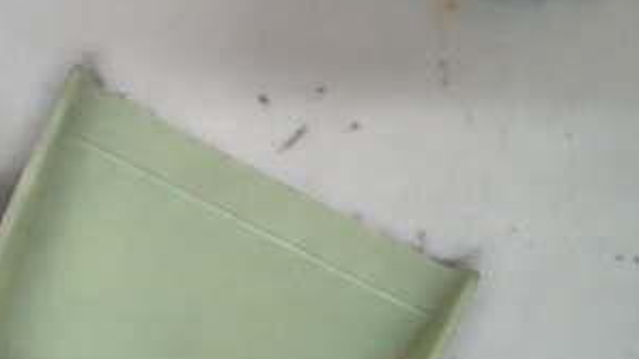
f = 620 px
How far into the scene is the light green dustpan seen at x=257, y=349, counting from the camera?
0.183m.
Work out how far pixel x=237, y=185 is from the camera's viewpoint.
0.177m.
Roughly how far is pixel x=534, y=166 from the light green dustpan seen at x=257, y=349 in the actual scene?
0.099m.
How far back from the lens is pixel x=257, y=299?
0.181m.
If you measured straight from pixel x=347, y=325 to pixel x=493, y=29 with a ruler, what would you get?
0.096m.
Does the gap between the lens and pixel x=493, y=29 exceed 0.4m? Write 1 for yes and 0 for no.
0
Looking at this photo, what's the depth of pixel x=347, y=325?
0.187m.
